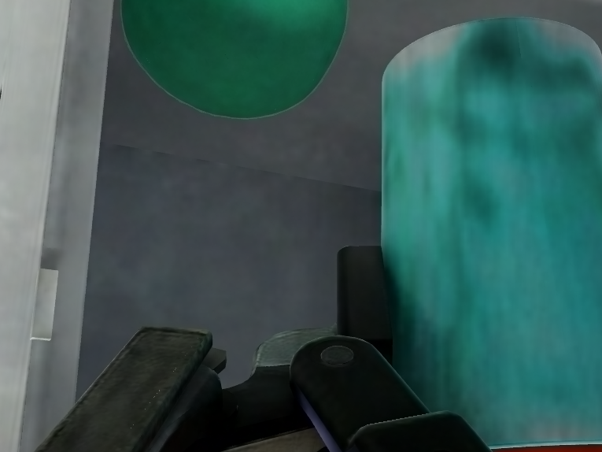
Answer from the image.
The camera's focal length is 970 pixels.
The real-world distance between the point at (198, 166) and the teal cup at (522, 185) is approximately 14.2 inches.
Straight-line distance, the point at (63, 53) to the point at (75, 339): 2.2 inches.
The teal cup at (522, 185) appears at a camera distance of 5.6 inches.
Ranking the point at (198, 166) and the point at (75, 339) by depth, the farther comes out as the point at (198, 166).
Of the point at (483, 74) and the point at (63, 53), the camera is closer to the point at (483, 74).
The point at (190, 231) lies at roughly 18.9 inches from the camera.
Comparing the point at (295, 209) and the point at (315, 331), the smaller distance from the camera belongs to the point at (315, 331).
